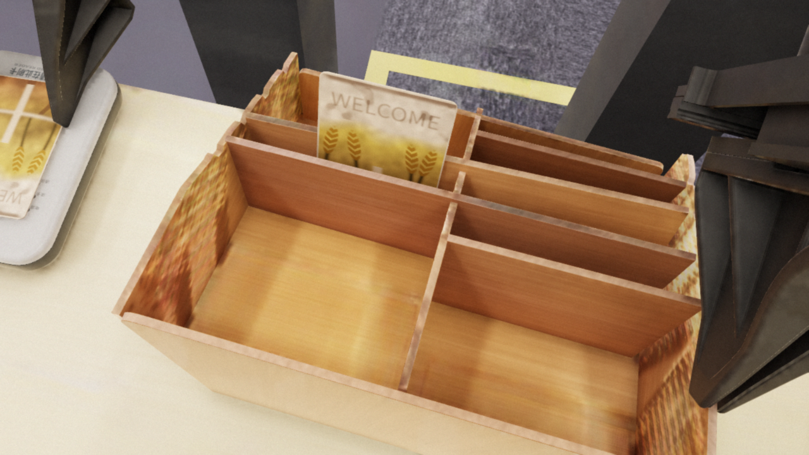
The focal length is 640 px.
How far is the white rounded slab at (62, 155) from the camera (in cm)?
37.1
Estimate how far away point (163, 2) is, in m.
1.375
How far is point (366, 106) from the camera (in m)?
0.249
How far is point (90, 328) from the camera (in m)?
0.345
